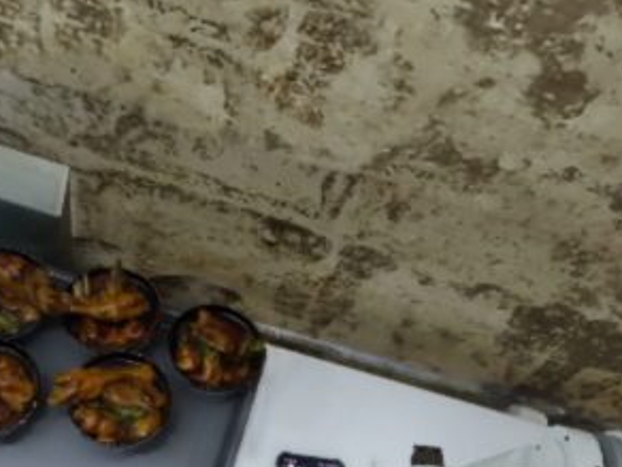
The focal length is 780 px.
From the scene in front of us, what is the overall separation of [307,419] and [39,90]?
453 millimetres

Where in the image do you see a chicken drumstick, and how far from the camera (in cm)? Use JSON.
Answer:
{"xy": [101, 306], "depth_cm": 82.9}

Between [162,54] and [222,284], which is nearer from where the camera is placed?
[162,54]

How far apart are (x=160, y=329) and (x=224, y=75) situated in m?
0.338

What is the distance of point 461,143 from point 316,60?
0.496 ft

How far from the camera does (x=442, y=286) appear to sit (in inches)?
34.54

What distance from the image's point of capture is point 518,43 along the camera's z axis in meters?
0.614

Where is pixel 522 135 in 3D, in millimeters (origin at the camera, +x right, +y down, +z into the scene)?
(184, -84, 684)

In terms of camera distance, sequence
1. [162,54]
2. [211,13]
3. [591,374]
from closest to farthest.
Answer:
[211,13], [162,54], [591,374]

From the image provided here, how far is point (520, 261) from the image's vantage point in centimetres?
81.6

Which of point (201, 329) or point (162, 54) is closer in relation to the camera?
point (162, 54)

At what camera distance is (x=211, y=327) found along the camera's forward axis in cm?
86.9

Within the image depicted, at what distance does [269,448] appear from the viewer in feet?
2.793

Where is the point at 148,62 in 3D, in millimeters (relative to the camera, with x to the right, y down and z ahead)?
(-146, -151, 704)

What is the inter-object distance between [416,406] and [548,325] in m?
0.182

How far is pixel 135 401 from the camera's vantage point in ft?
2.571

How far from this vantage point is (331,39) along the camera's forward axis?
64.5cm

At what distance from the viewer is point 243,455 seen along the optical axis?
84.0cm
